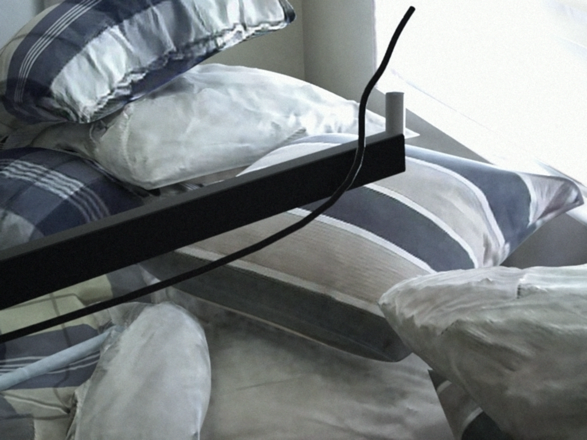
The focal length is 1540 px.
<question>Check the photo: how much farther is the spot at pixel <217, 47> than the spot at pixel <497, 259> (meters)?</question>
<answer>About 0.53m.</answer>
<question>Does the spot at pixel <74, 415> or the spot at pixel <31, 251> sit farther from the camera?</question>
<answer>The spot at pixel <74, 415>.</answer>
<question>Give the 3D distance separating the spot at pixel <176, 4> and the spot at pixel <299, 2>. [meters]</question>
<answer>About 0.96m.</answer>
<question>the depth at the spot at pixel <176, 4> (meters)?</question>
<answer>About 2.33m.</answer>
<question>Tell me how far into the scene the spot at pixel <299, 2> sits, measured from the camera. [meters]</question>
<answer>About 3.26m.</answer>
<question>Tell me if the spot at pixel <177, 378> is beyond 4m from the camera. True or false?</question>
<answer>False.</answer>
<question>How long would a straight line from the spot at pixel <31, 251> to the spot at pixel <74, 415> be (meters)?</question>
<answer>About 0.92m.</answer>
<question>The spot at pixel <217, 47> is how far from the spot at pixel <497, 259> (meters)?</question>
<answer>About 0.71m.</answer>
